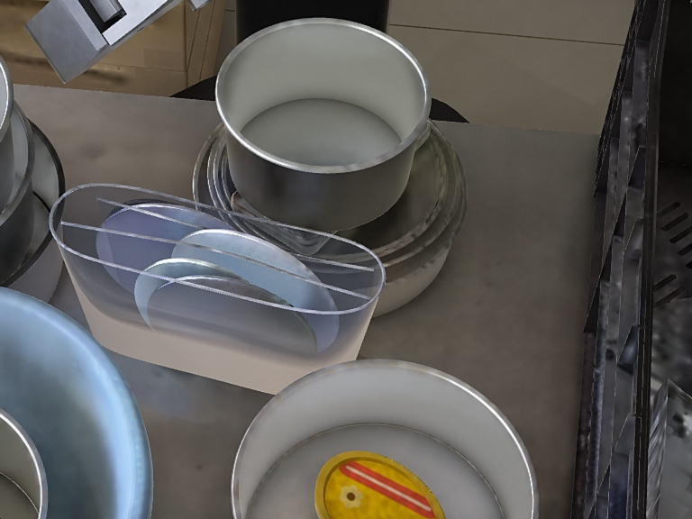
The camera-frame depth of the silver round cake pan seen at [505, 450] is 88.8 cm.
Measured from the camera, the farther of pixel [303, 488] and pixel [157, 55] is pixel [157, 55].
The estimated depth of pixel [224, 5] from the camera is 219.6 cm.
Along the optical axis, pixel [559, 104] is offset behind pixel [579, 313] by 108.9 cm.
